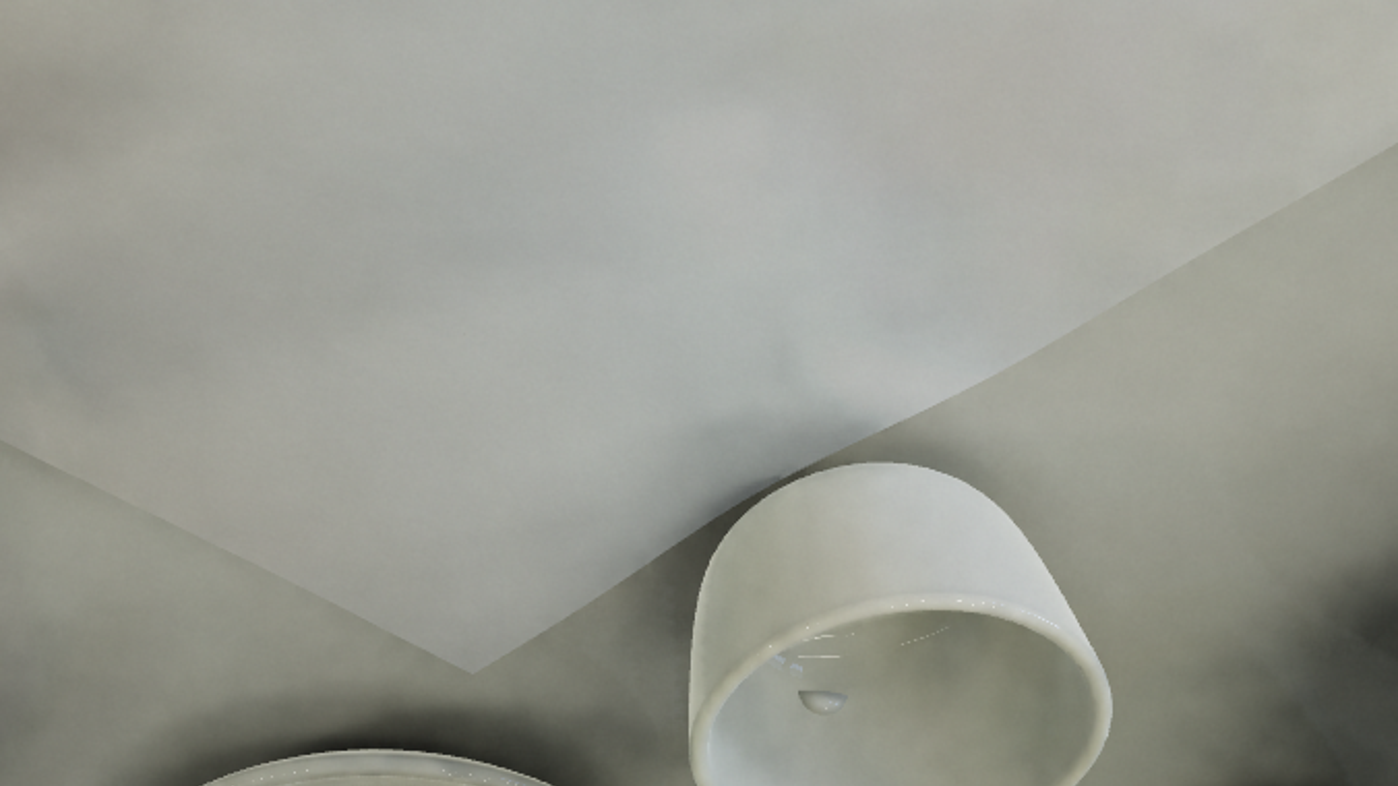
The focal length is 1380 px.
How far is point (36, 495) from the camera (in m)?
0.235
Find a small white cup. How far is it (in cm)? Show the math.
Pixel: (913, 590)
Edge pixels: (690, 678), (1085, 638)
Size in pixels = √((1085 − 690)² + (678 − 638)²) = 397 px
True size ≈ 5.6 cm
Distance = focal length × true size / size in pixels = 1380 × 5.6 / 397 = 19.5 cm
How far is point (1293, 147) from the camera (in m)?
0.194
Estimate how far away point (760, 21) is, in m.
0.180
